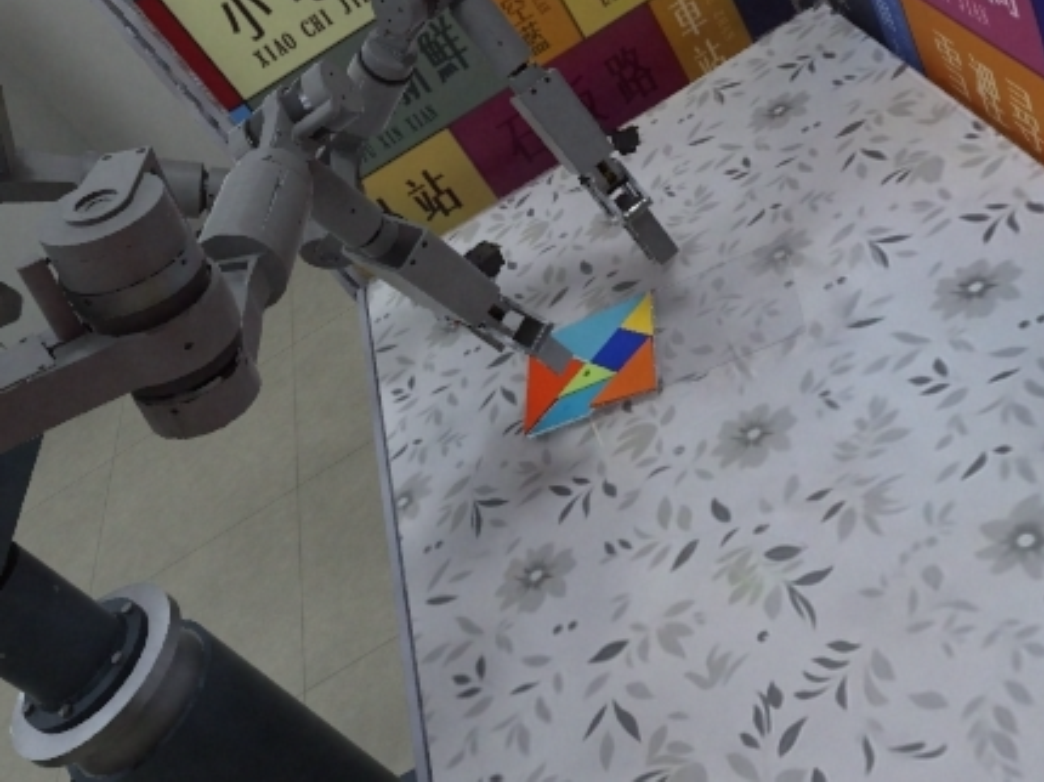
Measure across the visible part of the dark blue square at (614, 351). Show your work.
True size ≈ 4.9 cm
Opposite edges: (600, 366), (636, 332)
Size in the image = √((636 − 600)² + (366 − 332)²) = 50 px
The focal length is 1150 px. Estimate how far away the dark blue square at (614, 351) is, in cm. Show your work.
Distance = focal length × true size ÷ size in the image = 1150 × 4.9 ÷ 50 = 112.7 cm
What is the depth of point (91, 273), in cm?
52.3
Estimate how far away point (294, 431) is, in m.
2.803
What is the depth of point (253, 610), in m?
2.389
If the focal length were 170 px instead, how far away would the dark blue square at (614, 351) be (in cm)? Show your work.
Distance = focal length × true size ÷ size in the image = 170 × 4.9 ÷ 50 = 16.7 cm
